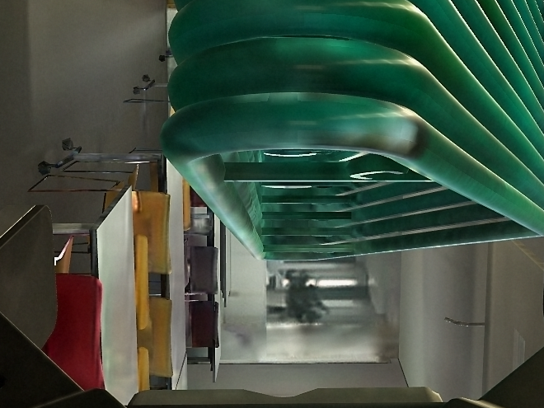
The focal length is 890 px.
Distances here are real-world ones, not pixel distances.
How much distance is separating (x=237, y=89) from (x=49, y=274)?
4.4 cm

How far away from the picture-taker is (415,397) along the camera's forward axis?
0.285 feet

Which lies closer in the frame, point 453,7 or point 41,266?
point 41,266

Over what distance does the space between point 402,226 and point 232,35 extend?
0.985 feet

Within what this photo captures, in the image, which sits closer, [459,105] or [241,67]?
[241,67]

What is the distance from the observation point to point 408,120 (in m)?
0.144

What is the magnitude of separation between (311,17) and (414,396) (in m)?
0.072

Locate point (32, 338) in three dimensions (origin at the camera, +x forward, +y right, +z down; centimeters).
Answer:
(14.1, -3.7, 2.1)

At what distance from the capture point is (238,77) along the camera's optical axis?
14.0 cm

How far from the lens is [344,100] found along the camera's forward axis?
13.8 centimetres

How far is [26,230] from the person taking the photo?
0.450 ft

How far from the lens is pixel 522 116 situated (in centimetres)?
26.1

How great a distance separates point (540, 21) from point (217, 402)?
268 mm

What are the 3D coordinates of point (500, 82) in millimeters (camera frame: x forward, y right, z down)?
(225, 59, -31)

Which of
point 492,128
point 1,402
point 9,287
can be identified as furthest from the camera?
point 492,128

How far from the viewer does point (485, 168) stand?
203 millimetres

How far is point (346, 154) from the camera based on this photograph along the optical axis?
49.9cm
